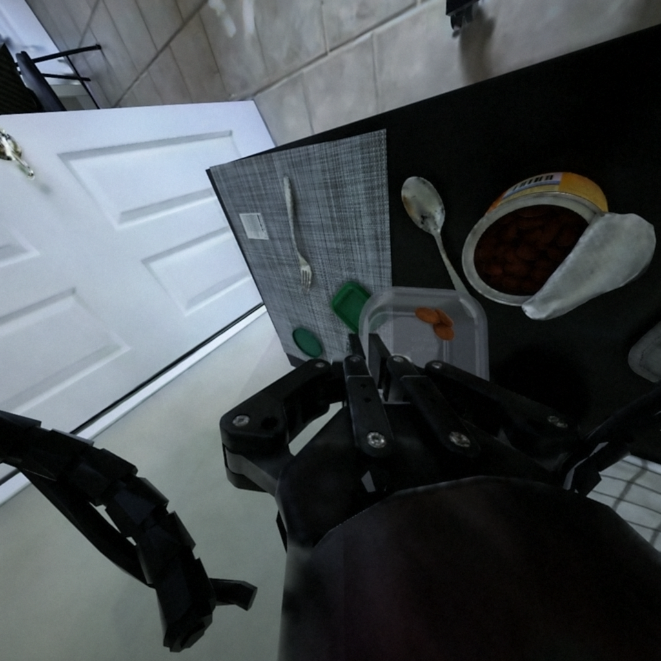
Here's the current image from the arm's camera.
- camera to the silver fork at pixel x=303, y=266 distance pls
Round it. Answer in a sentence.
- The camera is 43 centimetres from the silver fork at pixel x=303, y=266.
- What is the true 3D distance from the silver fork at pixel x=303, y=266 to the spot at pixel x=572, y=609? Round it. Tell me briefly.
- About 43 centimetres apart.
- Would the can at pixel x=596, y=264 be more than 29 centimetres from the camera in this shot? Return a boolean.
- False
